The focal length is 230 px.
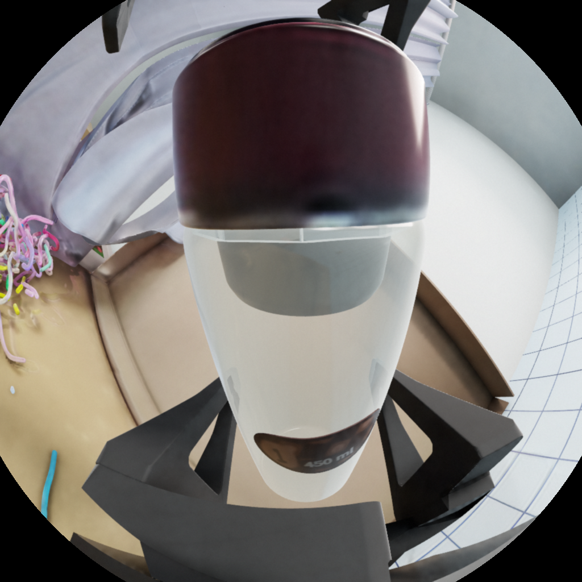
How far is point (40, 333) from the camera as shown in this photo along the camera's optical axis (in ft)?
0.628

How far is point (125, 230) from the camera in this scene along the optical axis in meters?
0.400

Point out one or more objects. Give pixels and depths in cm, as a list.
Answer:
- clear container (336, 291): 3.8 cm

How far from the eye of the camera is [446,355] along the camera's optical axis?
16.78 inches

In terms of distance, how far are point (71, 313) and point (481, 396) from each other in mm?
905

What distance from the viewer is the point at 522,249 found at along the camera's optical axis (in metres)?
0.531

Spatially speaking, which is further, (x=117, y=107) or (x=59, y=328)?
(x=59, y=328)

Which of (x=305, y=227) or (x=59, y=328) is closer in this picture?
(x=305, y=227)

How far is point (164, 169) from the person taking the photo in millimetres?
324

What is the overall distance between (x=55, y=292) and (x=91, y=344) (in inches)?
4.80

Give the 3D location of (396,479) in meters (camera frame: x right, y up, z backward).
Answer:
(0.043, -0.077, -0.065)

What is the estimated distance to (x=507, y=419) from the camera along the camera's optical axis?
1.38 inches

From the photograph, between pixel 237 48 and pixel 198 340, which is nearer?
pixel 237 48

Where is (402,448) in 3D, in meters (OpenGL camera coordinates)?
(0.048, -0.068, -0.074)

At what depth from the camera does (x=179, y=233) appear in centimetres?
45.8

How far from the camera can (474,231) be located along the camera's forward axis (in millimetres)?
560

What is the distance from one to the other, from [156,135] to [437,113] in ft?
4.826

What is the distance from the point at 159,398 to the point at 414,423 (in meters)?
0.516
